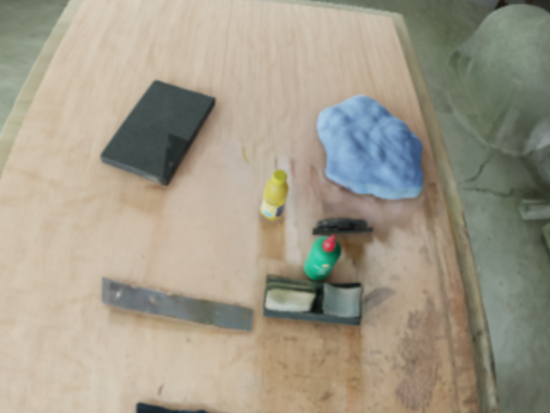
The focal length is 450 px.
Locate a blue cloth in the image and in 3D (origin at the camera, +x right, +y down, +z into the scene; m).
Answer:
(393, 164), at (0.252, -0.086, 0.928)

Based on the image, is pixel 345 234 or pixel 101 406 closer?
pixel 101 406

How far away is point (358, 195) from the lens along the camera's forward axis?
923 mm

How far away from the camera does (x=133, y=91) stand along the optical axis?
100.1cm

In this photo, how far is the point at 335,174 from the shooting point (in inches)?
36.38

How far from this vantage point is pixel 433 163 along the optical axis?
99.7 centimetres

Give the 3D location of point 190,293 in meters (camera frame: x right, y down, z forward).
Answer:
(-0.148, 0.154, 0.770)

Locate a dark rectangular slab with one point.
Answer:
(159,123)

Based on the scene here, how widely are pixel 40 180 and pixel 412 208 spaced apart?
2.565 feet

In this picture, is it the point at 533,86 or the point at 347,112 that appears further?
the point at 533,86

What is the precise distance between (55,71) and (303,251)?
0.757 metres

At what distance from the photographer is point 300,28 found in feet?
3.939

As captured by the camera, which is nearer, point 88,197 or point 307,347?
point 307,347

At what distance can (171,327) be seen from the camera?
734 mm

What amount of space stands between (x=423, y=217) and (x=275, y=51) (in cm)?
57.5

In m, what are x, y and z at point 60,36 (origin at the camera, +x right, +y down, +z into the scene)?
(-0.609, -0.472, 1.103)

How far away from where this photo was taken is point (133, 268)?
0.779 m

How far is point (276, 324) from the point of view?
2.497ft

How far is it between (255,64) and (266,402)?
2.603ft

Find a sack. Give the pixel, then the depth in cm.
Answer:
(532,78), 177.6 cm

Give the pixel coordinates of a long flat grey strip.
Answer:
(205, 316)
